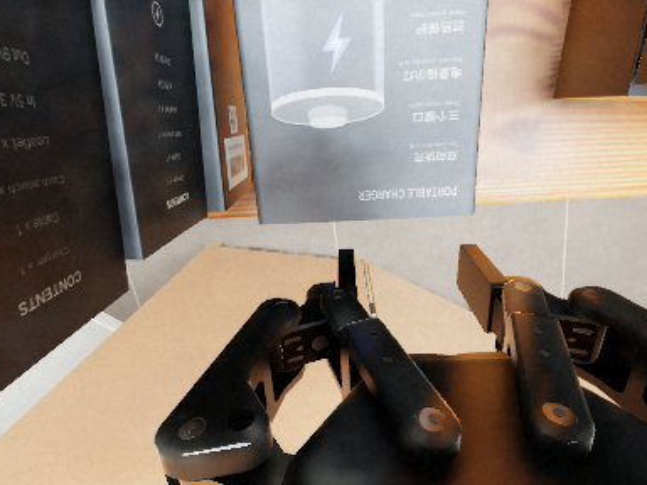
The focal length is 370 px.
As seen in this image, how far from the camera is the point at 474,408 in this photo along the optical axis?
8.2 centimetres

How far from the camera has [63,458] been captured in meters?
0.364

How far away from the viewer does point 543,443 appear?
6.9cm

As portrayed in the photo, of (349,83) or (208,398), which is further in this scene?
(349,83)

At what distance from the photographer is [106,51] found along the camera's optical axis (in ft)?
0.324

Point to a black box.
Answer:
(139, 49)

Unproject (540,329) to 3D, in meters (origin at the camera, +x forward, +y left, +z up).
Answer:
(0.095, -0.056, -0.022)

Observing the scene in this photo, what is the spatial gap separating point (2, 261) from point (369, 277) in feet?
2.680

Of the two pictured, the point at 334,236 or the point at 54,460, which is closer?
the point at 54,460

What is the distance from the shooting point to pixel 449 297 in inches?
40.62

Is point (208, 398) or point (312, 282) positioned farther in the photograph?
point (312, 282)

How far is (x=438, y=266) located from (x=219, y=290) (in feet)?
1.920

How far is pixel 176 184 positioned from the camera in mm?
139

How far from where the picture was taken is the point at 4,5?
0.232 feet

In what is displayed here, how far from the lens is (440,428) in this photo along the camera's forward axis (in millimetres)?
70

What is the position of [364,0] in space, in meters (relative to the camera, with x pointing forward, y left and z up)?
(0.144, -0.016, 0.094)

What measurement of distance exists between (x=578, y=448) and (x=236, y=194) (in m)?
0.169

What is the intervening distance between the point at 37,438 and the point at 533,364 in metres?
0.484
